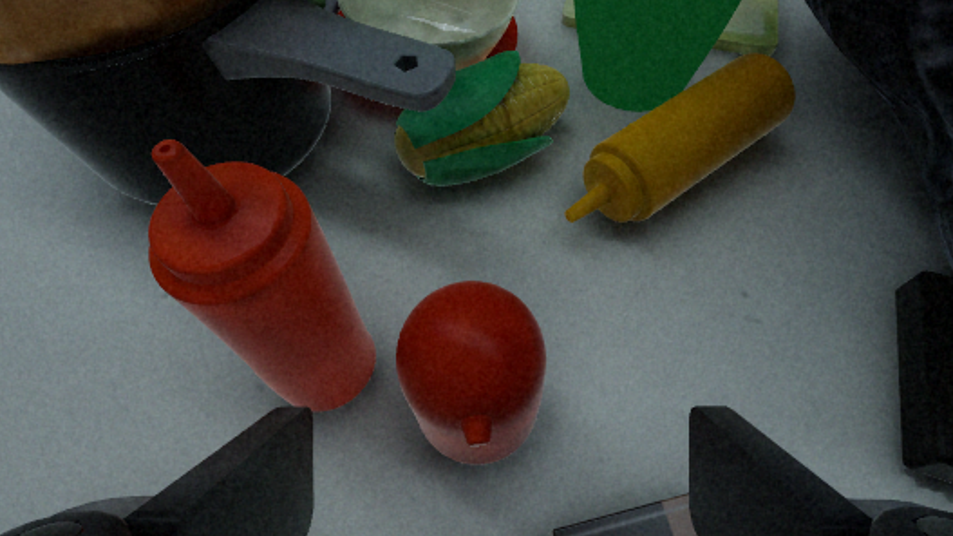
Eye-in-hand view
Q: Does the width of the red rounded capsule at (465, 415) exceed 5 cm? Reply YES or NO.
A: NO
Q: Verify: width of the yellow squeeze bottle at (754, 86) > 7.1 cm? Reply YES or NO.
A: NO
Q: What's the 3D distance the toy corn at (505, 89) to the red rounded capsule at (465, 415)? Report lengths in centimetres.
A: ~13 cm
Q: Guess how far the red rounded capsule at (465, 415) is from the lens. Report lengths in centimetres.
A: About 13 cm.
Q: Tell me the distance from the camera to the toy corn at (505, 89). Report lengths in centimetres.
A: I'd estimate 20 cm.
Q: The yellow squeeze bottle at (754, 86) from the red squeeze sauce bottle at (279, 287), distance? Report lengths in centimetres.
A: Just about 19 cm.
